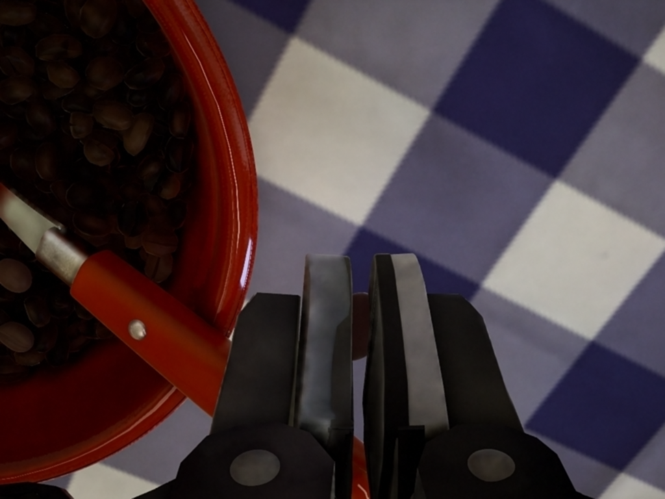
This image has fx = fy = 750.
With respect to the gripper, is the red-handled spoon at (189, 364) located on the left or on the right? left
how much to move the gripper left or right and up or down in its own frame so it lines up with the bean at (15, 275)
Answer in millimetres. 83mm to the left / 34mm down
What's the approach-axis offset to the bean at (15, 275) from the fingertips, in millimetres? 77mm
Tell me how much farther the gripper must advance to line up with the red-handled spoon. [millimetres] 49mm
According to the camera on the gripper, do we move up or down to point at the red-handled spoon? down
